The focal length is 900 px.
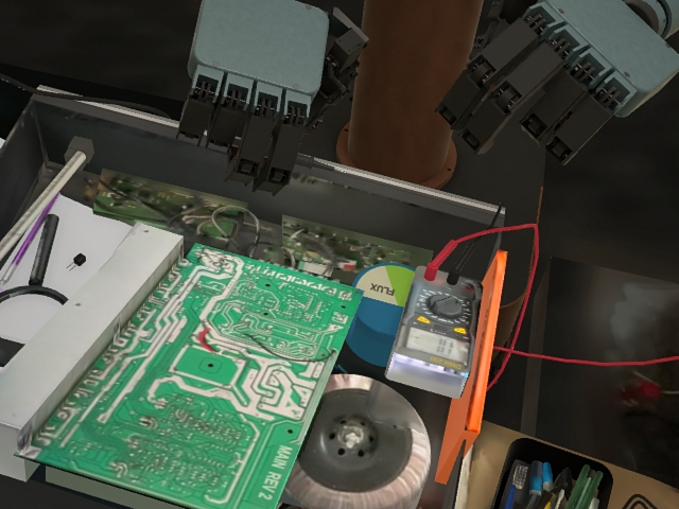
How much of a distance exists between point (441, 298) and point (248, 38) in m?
0.27

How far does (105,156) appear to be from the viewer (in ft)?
2.90

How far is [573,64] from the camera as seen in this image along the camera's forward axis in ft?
2.11

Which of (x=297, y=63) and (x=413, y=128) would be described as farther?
(x=413, y=128)

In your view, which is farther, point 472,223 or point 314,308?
point 472,223

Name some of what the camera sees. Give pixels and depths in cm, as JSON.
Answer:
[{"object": "grey multimeter", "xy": [444, 368], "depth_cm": 68.9}, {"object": "green circuit board", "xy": [178, 346], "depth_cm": 68.1}, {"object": "black magnifying glass", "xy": [37, 276], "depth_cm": 80.1}, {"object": "white tube", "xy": [30, 217], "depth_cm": 80.6}]

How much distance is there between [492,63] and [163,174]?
14.69 inches

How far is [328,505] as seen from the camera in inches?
26.12

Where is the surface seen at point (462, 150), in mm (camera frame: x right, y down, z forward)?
(197, -168, 1449)

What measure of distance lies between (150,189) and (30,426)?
366 mm

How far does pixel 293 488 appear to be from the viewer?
26.40 inches

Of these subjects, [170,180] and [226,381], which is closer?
[226,381]

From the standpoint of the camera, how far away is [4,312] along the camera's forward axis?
78.8cm

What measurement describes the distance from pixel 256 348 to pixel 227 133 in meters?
0.18

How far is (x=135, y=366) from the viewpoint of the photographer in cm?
65.2

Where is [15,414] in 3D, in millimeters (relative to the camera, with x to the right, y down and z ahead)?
(-203, 100, 562)

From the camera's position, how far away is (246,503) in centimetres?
56.2

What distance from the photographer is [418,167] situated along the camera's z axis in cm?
134.6
